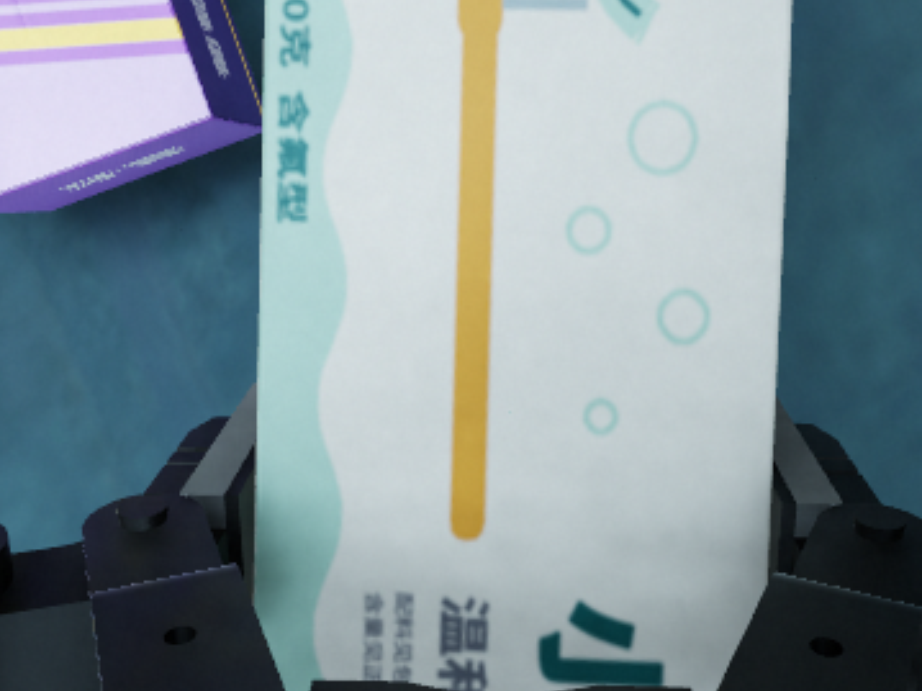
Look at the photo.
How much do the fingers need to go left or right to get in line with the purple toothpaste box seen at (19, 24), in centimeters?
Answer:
9.1cm to the left.
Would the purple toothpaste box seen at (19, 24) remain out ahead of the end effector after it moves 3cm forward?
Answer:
Yes.
